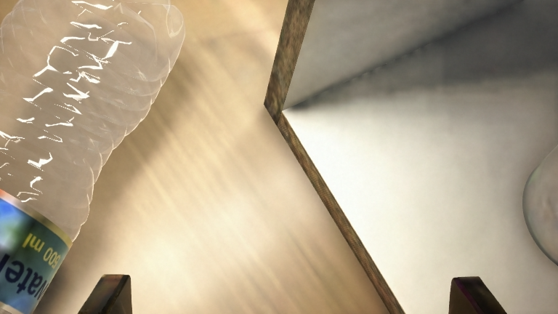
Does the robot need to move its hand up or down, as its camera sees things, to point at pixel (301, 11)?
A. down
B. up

B. up

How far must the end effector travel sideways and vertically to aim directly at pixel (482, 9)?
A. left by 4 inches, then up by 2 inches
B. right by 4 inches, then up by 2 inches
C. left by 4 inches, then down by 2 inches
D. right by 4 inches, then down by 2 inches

B. right by 4 inches, then up by 2 inches

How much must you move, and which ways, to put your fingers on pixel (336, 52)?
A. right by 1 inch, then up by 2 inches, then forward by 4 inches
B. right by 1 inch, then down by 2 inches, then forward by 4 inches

A. right by 1 inch, then up by 2 inches, then forward by 4 inches

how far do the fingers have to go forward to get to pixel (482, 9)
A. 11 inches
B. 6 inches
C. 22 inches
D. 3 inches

B. 6 inches

